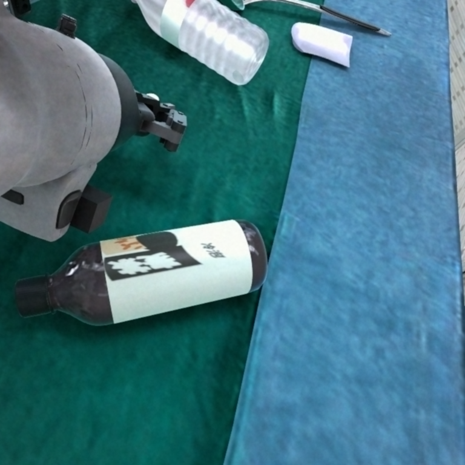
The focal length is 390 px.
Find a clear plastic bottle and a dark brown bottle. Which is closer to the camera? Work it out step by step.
Clear plastic bottle: at (189, 19), depth ≈ 43.6 cm
Dark brown bottle: at (137, 270), depth ≈ 28.2 cm
Depths: 28.2 < 43.6
Answer: dark brown bottle
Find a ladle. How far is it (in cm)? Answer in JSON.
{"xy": [329, 11], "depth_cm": 56.9}
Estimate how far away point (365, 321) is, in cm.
37.6
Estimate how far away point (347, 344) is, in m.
0.36
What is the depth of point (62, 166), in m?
0.21
